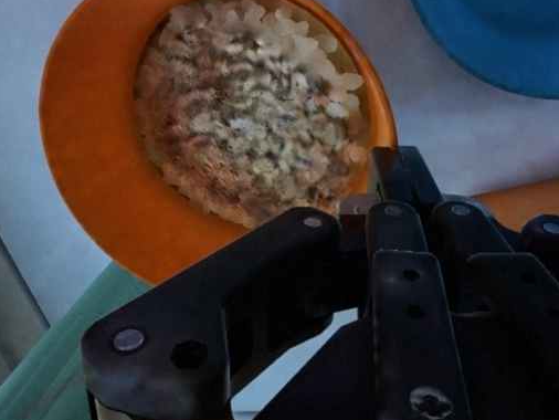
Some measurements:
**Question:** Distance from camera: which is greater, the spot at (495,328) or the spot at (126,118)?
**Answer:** the spot at (126,118)

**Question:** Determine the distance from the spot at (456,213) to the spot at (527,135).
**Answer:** 157 mm

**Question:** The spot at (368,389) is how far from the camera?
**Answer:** 81 mm

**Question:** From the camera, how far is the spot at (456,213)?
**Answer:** 120 mm

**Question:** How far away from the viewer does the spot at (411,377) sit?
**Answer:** 75 mm

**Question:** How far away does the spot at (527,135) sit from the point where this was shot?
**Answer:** 252 mm

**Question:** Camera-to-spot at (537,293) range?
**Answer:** 90 mm

